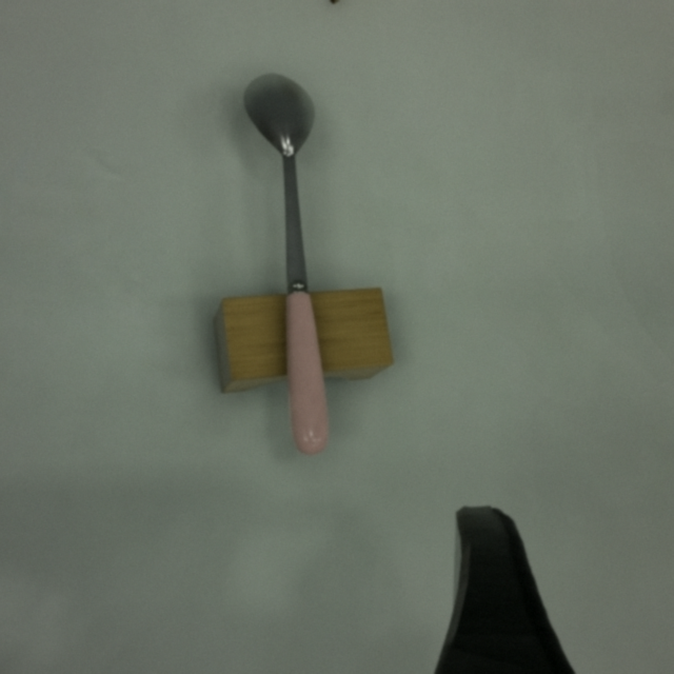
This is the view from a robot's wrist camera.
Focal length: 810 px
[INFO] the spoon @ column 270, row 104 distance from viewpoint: 29.1 cm
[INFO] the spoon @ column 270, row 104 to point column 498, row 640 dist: 24.6 cm
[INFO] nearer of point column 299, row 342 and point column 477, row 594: Point column 477, row 594
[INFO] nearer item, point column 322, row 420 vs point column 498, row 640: Point column 498, row 640
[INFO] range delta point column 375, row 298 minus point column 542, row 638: 21.5 cm
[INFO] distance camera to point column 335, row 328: 28.5 cm
